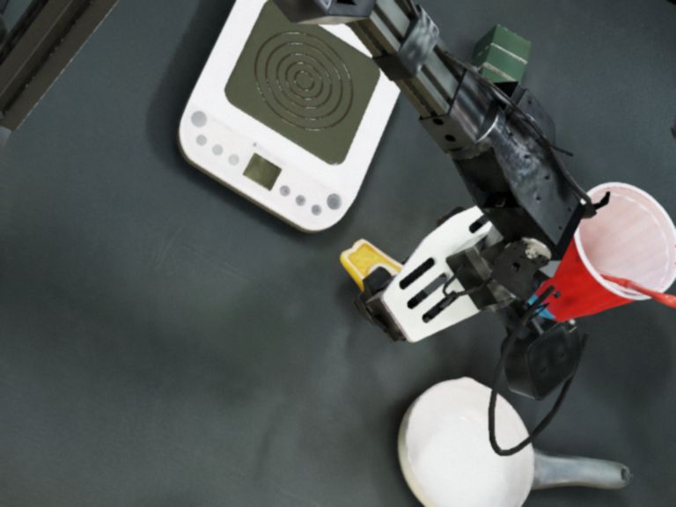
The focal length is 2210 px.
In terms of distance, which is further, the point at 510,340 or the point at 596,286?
the point at 596,286

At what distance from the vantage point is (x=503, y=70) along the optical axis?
185.7 cm

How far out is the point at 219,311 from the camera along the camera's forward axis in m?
1.687

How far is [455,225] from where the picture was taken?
1.623 metres

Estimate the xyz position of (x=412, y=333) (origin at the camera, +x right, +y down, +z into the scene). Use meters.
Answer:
(0.053, 0.057, 1.586)

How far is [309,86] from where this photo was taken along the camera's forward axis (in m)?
1.763

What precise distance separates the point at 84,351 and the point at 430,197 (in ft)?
1.147

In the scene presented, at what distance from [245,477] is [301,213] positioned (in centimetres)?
21.9

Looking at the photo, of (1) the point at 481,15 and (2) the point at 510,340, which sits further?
(1) the point at 481,15

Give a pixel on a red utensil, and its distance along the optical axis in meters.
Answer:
(607, 276), 1.735 meters

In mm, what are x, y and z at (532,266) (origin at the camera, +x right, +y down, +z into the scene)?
(134, 9, 1524)

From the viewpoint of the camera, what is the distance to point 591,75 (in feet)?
6.407

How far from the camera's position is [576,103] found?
1.932 metres

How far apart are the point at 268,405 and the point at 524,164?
0.320m

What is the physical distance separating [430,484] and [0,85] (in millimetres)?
951

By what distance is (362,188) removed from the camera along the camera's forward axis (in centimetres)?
179.2

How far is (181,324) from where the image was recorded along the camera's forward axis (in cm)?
166.7

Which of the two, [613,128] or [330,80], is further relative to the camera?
[613,128]
